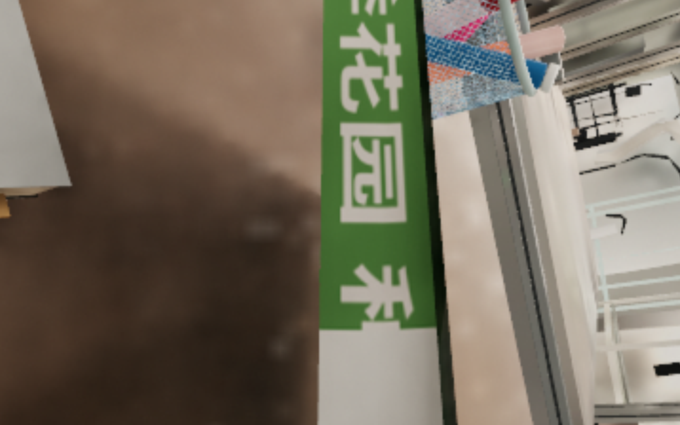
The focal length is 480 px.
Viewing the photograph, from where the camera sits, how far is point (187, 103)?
0.187m

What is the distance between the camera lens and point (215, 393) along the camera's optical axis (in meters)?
0.163

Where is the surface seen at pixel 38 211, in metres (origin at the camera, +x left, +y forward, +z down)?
(0.078, 0.130, 0.001)

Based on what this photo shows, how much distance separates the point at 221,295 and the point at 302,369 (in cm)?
5.6

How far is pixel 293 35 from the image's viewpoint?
266 millimetres

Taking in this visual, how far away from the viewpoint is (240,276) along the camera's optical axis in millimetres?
188

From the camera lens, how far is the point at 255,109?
222mm

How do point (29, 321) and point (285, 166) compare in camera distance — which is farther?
point (285, 166)

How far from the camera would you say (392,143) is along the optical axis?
0.067m

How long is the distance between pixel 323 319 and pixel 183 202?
12.9 cm

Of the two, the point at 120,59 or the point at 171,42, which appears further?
the point at 171,42

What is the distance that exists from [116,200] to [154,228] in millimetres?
15

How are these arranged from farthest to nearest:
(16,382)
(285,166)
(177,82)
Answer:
(285,166) → (177,82) → (16,382)

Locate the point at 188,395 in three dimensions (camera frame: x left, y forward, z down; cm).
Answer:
(4.9, 15.4, 6.0)

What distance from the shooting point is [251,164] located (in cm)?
21.1

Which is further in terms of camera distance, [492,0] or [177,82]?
[492,0]

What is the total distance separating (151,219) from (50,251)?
34 millimetres

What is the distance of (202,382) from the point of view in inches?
6.28

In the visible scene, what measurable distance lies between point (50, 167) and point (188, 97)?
0.094 m

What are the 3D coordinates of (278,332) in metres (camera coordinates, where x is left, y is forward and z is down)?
(0.026, 0.199, 0.051)

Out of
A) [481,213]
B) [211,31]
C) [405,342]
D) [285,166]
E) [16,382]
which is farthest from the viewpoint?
[481,213]

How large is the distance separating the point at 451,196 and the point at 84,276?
37.2 cm

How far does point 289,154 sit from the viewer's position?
237mm
